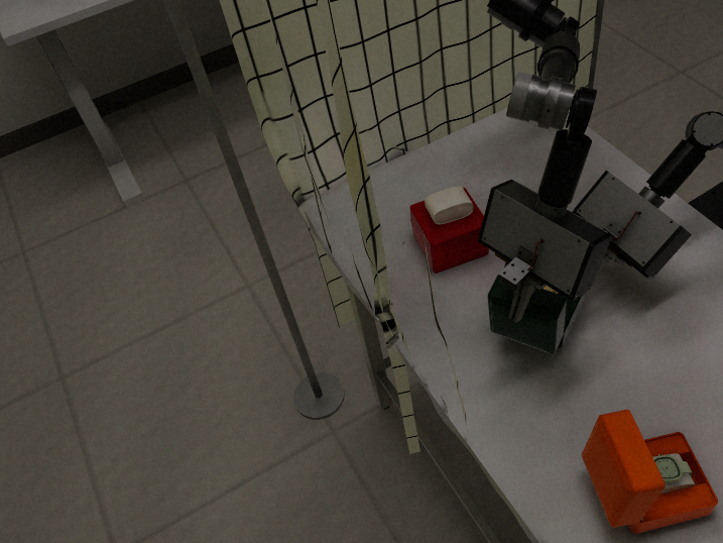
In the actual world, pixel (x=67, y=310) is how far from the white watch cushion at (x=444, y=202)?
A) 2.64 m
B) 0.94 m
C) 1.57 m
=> C)
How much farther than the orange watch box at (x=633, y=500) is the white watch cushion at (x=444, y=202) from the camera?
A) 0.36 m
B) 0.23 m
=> A)
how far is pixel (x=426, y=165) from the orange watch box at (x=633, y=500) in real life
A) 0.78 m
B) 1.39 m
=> A)
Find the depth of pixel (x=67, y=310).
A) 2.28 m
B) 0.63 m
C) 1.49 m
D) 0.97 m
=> A)
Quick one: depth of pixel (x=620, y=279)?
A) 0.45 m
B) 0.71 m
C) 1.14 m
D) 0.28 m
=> C)
